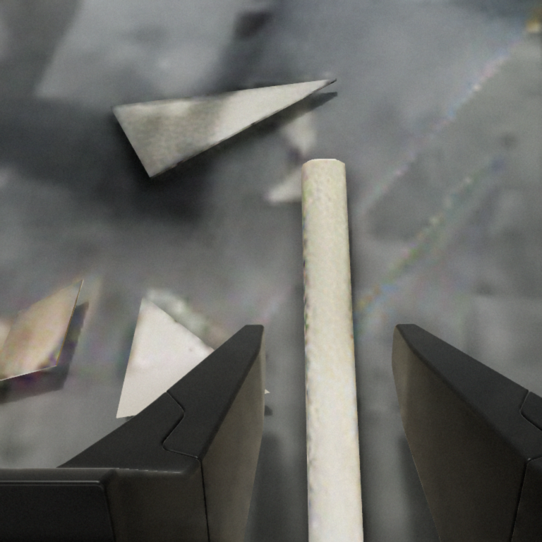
In the image seen by the wrist camera, must the arm shift upward or downward to aim at the wooden stick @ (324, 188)?
Answer: up
Given the gripper's current pointing direction, how far ahead of the fingertips is the wooden stick? I need it in millimeters. Digits only.
Answer: 29
Give me the range from the camera to pixel (333, 241). I need it in millimeters. Digits only.
Answer: 123
